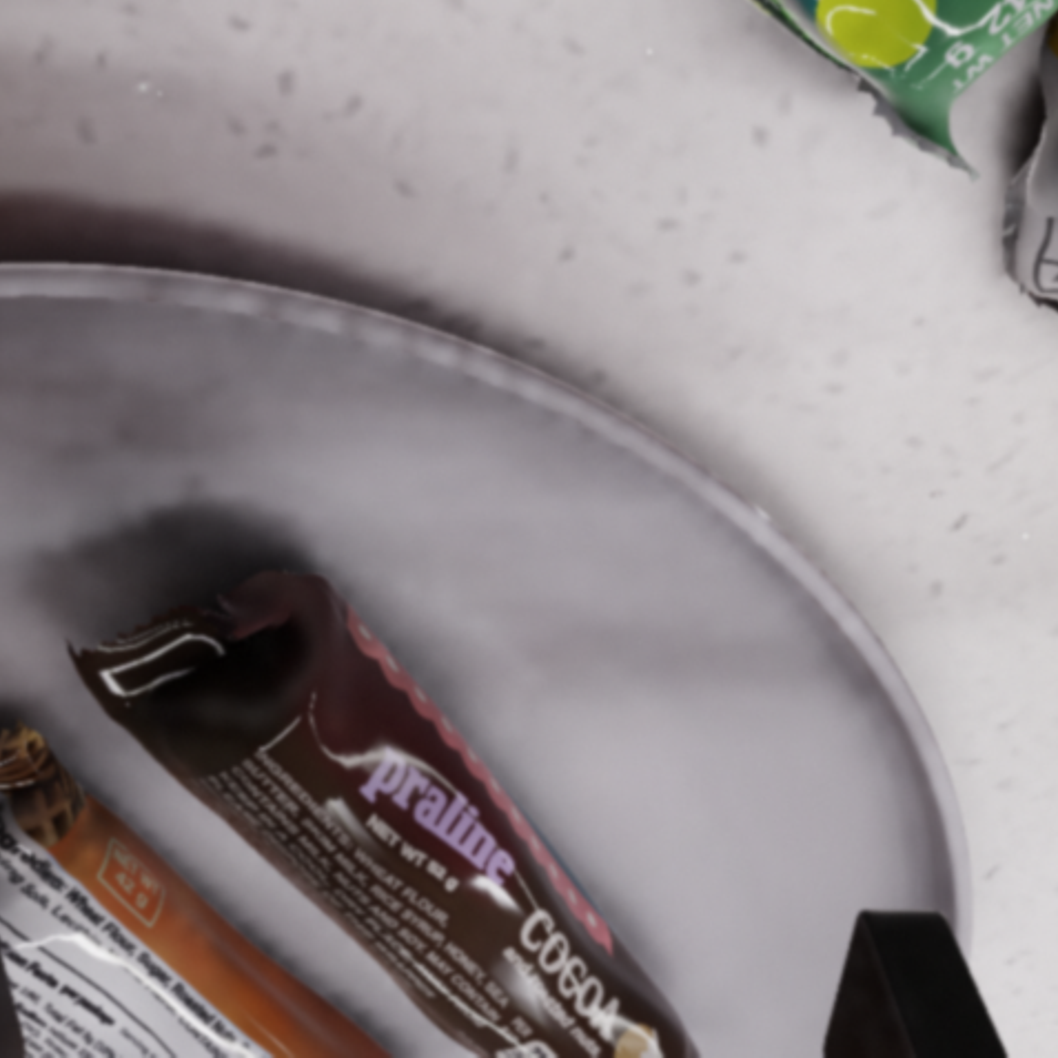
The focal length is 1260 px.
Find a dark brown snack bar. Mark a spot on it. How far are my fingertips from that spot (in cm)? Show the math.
Where the fingertips would meet: at (425, 894), depth ≈ 12.4 cm
Dark brown snack bar: at (296, 784), depth ≈ 16.4 cm
Forward = object depth - fingertip depth = 16.4 - 12.4 = 4.0 cm
Right of the fingertips ≈ -1.7 cm
Down from the fingertips ≈ -0.3 cm
Total distance = sqrt(forward^2 + right^2 + down^2) = sqrt(4.0^2 + (-1.7)^2 + (-0.3)^2) = 4.4 cm
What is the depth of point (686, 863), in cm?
21.1
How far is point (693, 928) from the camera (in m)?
0.22
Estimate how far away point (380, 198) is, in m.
0.16
